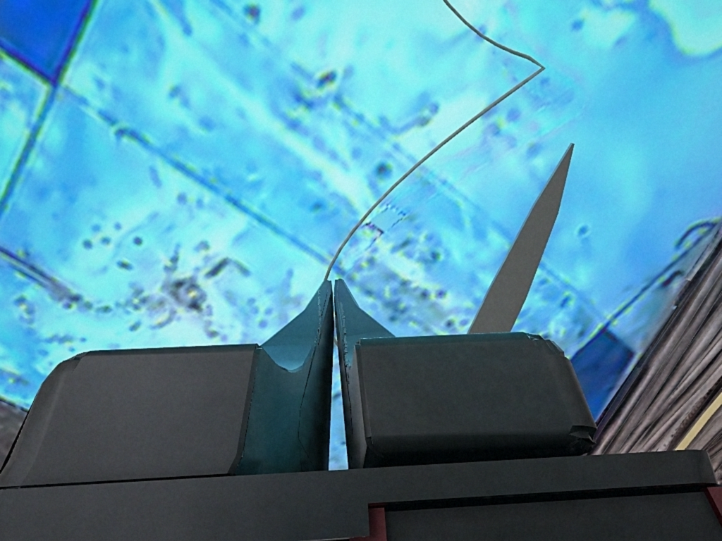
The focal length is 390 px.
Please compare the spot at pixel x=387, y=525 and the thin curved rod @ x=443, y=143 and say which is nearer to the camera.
The spot at pixel x=387, y=525.
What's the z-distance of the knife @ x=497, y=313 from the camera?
15.4 centimeters.
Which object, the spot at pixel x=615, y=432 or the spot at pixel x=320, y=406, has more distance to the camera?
The spot at pixel x=615, y=432.
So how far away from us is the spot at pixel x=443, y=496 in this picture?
2.9 centimeters.
